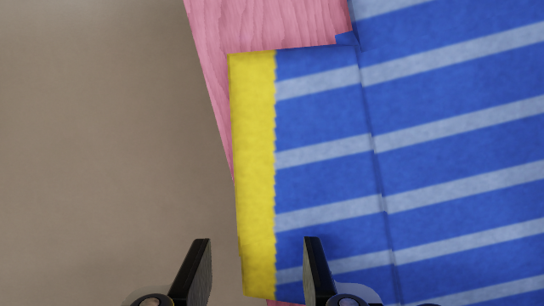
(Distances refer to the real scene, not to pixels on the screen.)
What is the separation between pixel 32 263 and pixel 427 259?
0.954 ft

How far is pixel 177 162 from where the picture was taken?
0.814 feet

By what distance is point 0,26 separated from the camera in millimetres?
228

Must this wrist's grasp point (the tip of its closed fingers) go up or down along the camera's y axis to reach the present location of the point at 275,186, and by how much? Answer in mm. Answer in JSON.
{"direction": "up", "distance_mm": 29}

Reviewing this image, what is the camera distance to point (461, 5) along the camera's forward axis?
11.8 centimetres

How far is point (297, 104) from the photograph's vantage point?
12.6cm

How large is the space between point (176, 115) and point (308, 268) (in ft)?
0.547

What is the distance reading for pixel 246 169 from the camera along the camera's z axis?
0.132 metres

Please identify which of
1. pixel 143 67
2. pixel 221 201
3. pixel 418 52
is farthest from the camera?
pixel 221 201

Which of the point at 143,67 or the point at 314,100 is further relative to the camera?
the point at 143,67

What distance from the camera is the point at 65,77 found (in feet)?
0.771

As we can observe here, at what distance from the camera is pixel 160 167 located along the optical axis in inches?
9.81

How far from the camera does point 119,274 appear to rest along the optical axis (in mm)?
269

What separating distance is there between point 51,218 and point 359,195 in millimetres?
244

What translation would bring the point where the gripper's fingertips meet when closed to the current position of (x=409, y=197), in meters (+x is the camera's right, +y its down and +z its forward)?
(0.061, -0.025, 0.001)

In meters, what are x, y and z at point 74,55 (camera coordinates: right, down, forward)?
(-0.138, -0.068, 0.232)

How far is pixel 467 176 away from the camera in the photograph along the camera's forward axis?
0.132m

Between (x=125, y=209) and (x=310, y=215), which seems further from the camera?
(x=125, y=209)

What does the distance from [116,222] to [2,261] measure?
0.101 meters

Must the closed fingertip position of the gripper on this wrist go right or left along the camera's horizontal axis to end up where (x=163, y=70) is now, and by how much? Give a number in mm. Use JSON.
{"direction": "left", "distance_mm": 70}

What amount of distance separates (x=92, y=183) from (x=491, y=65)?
0.259m

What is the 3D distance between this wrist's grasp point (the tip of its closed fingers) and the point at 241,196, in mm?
26

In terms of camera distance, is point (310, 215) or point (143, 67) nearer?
point (310, 215)

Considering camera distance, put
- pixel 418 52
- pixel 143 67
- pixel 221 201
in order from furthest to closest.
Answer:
pixel 221 201 > pixel 143 67 > pixel 418 52

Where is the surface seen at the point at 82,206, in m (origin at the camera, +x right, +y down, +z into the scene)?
(-0.146, 0.041, 0.256)

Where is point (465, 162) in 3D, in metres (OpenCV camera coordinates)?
(0.076, 0.004, 0.131)
